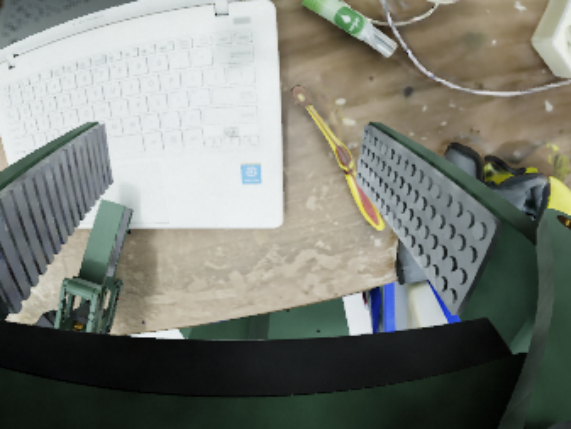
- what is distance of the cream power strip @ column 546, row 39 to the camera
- 205 millimeters.
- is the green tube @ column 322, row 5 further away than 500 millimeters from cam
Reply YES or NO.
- NO.
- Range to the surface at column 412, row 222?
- 75 millimeters.
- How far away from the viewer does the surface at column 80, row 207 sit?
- 75 millimeters.
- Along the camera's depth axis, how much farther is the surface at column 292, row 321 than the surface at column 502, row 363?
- 918 millimeters.
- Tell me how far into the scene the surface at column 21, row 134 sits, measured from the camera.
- 242 millimeters.
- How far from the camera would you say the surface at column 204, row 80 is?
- 234 millimeters.
